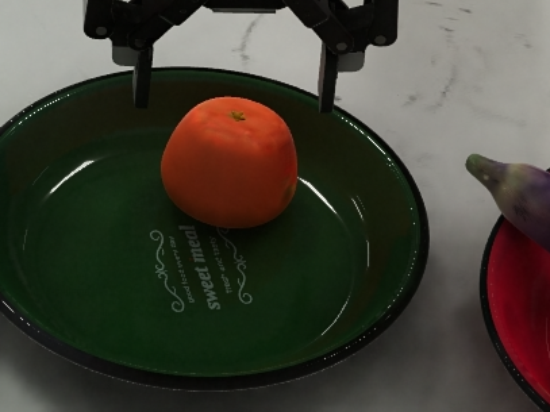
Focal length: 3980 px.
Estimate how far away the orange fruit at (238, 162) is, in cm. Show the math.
Actual size ~ 6.6 cm
Edges: (161, 162), (296, 162)
Size in pixels = 296 - 161 = 135 px
Depth = focal length * actual size / size in pixels = 3980 * 6.6 / 135 = 194.6 cm
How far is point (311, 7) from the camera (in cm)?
186.3
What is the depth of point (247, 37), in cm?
206.0
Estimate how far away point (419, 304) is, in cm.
192.1
